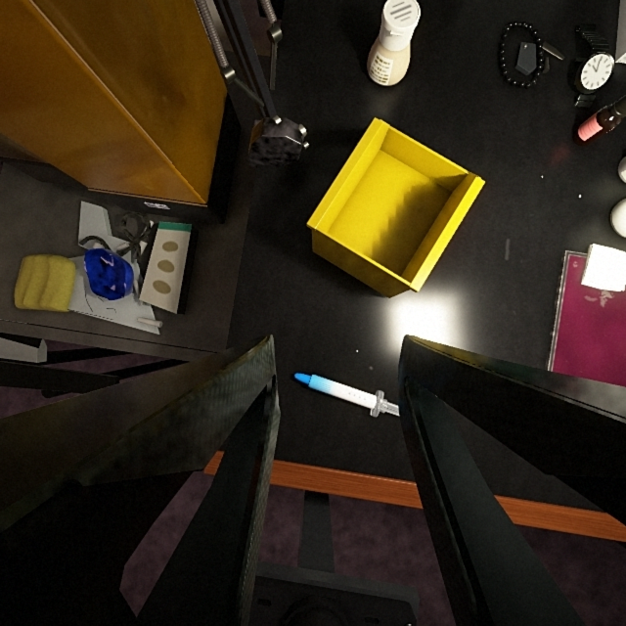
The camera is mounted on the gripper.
Q1. quick q: the yellow sponge block at (49,282) farther from cam than the cream container at (392,67)? Answer yes or no.
A1. yes

Q2. depth check: the spotted card box at (169,294) vs the blue-and-white syringe at (316,380), which is farther
A2. the spotted card box

Q3. Need depth of the small yellow bin at (378,234) from the camera.
A3. 12.4 inches

Q4. I want to know how far the bead bracelet at (539,45) is from the camera.
A4. 12.8 inches

Q5. What's the range from the camera to point (311,173)?
A5. 12.8 inches

